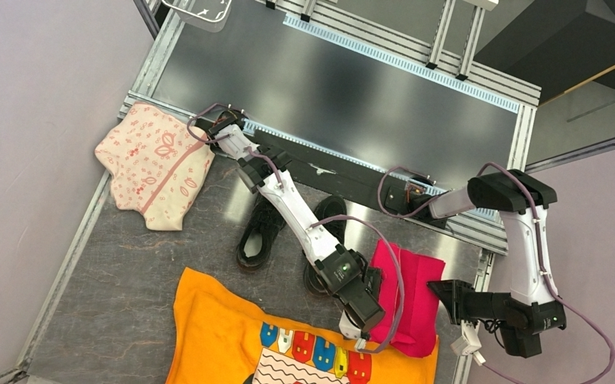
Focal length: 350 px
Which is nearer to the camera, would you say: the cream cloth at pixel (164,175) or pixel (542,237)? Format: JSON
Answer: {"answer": "pixel (542,237)"}
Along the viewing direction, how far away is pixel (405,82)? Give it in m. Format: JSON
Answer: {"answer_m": 1.128}
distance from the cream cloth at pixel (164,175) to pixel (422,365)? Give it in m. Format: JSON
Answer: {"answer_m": 0.874}
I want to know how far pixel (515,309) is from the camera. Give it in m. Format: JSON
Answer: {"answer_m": 0.656}
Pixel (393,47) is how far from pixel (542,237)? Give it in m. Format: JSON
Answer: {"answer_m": 0.781}
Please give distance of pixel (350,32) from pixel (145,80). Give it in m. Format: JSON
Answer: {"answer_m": 0.662}
